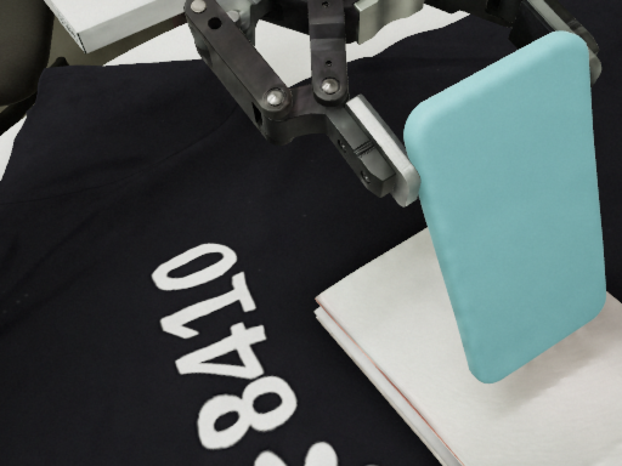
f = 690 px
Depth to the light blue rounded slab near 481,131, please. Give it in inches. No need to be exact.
9 inches
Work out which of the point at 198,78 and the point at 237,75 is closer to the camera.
The point at 237,75
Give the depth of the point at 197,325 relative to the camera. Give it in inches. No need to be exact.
17 inches
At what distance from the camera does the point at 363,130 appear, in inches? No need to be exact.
9 inches
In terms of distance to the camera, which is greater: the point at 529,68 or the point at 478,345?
The point at 478,345
